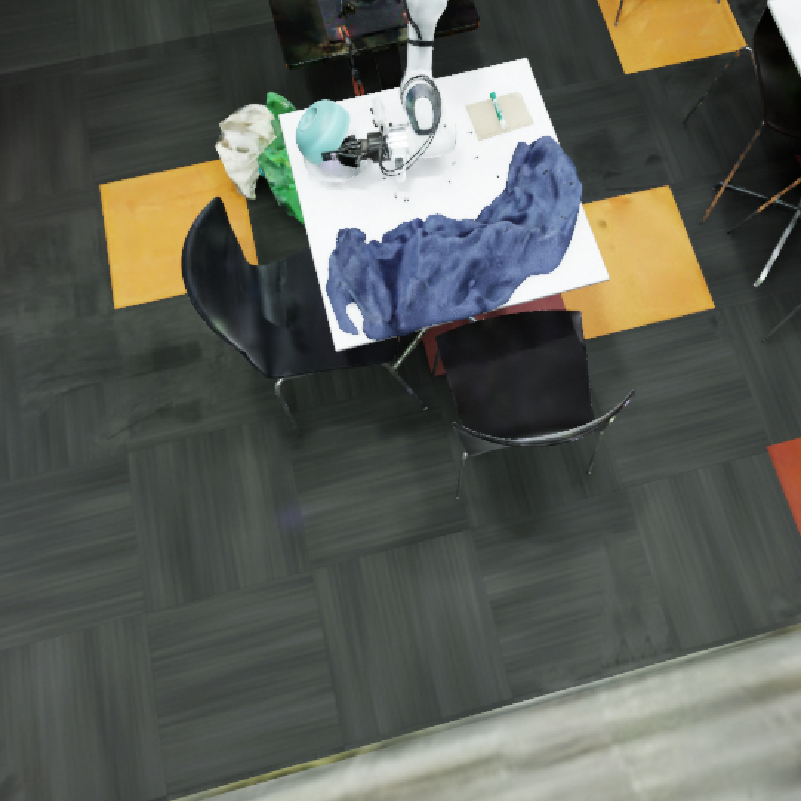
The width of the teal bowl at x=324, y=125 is 0.16 m.
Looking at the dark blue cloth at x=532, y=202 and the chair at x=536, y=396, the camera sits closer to the dark blue cloth.
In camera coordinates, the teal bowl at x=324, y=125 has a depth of 1.34 m.
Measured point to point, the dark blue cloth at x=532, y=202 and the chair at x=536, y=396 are 0.56 m apart.
